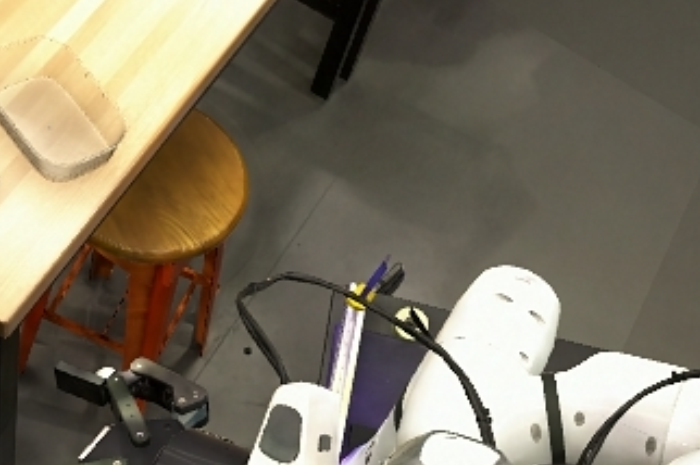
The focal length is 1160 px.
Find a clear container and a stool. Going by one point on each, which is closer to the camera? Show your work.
Clear container: pixel (20, 83), depth ≈ 150.7 cm
Stool: pixel (207, 174), depth ≈ 191.9 cm
Compare the depths: 150.7 < 191.9
Closer: clear container
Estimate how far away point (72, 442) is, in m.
2.334
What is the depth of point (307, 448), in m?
0.652
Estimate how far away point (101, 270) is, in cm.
249.9
